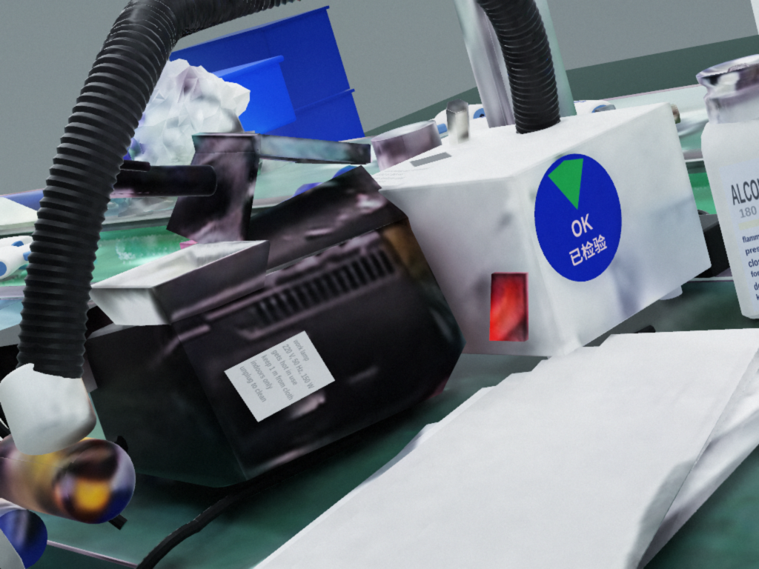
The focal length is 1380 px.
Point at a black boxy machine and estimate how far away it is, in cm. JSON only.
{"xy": [350, 297], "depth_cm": 69.8}
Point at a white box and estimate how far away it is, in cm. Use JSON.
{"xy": [504, 244], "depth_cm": 68.6}
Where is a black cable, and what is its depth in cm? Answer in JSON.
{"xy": [244, 492], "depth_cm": 64.5}
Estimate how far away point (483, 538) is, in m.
0.501
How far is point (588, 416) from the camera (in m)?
0.588
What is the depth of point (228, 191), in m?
0.712
